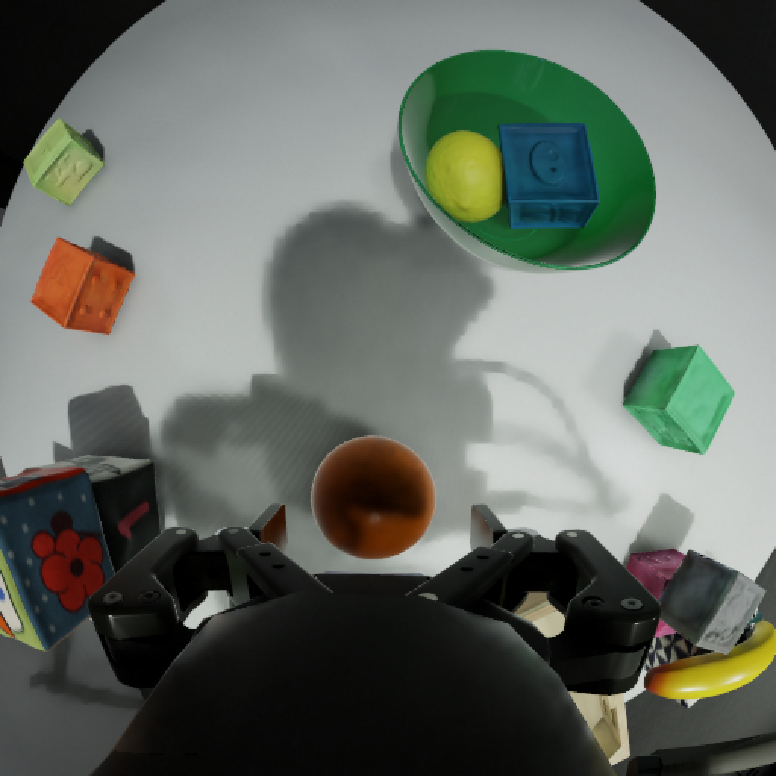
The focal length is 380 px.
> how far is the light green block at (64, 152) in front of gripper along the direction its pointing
Still 0.025 meters.
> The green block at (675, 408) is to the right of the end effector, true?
Yes.
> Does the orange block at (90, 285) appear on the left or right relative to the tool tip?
Going by the photo, left.
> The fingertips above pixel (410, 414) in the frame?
No.
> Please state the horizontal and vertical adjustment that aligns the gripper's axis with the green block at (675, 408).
You'd move 0.189 meters to the right and 0.050 meters up.
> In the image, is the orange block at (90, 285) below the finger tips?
No.
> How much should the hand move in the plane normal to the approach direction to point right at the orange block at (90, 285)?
To line the gripper up with the orange block at (90, 285) in its own frame, it should move 0.206 meters to the left and 0.135 meters up.
